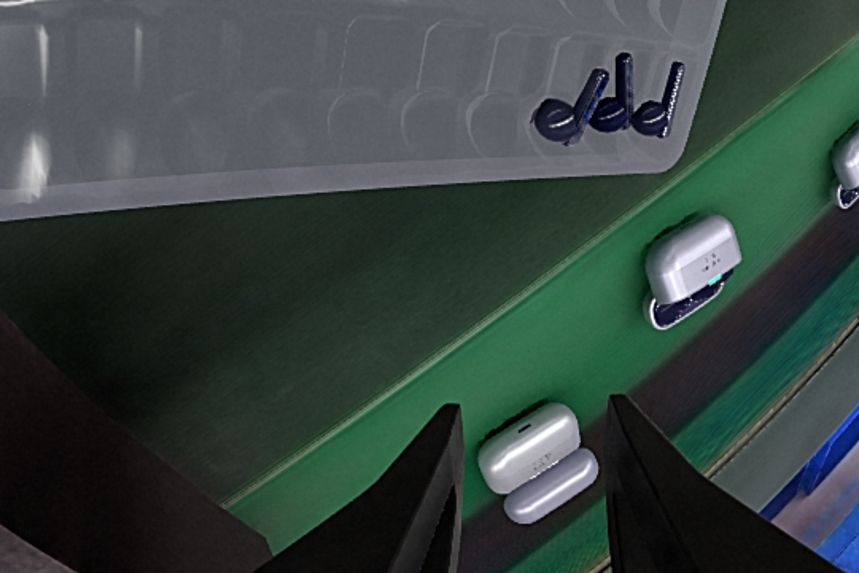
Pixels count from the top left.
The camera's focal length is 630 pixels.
Q: What's the distance between the gripper's fingertips and the earbud case at column 697, row 261, in centimetres? A rough figure will do.
A: about 22 centimeters
Q: Which way, and how far, should the hand shift sideways to be centered on the surface at column 56, row 416, in centimetres? A rough figure will do.
A: left 14 centimeters
Q: What's the distance from the claw tips to the surface at column 341, row 206, in centimetres? A rough figure will do.
A: about 12 centimeters
Q: How far does the camera sit from the surface at column 56, row 416, in centimetres? A rough figure will do.
A: about 15 centimeters
